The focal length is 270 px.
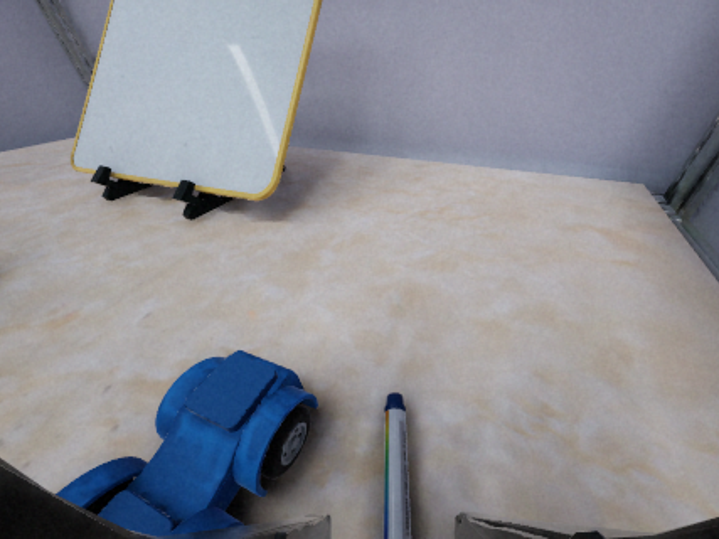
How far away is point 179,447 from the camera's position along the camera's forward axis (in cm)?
11.4

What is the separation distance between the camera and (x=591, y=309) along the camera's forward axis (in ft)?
0.570

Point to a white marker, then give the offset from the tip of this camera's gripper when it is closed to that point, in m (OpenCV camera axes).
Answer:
[398,425], offset (0.008, 0.009, 0.051)

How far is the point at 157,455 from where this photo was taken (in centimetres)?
11.4

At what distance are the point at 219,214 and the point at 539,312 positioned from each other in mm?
336

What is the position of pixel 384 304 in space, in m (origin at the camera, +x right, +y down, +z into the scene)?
(0.021, 0.025, 0.198)

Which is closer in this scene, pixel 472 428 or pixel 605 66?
pixel 472 428

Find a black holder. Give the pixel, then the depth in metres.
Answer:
(204, 202), 0.334 metres

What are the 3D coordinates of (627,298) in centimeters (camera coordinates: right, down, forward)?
(19.4, 2.1, 17.7)

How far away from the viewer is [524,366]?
14.8 cm

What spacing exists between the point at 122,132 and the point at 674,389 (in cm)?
58.4

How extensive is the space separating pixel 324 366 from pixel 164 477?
0.077 m

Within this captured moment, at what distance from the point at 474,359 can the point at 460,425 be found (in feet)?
0.129

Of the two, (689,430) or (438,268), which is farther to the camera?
(438,268)

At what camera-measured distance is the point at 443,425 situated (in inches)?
5.11

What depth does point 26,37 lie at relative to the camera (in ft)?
2.191

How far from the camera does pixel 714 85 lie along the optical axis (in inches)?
10.59

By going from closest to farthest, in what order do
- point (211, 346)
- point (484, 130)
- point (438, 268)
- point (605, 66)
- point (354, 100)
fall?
1. point (211, 346)
2. point (438, 268)
3. point (605, 66)
4. point (484, 130)
5. point (354, 100)

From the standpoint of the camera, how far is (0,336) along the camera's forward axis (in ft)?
0.689
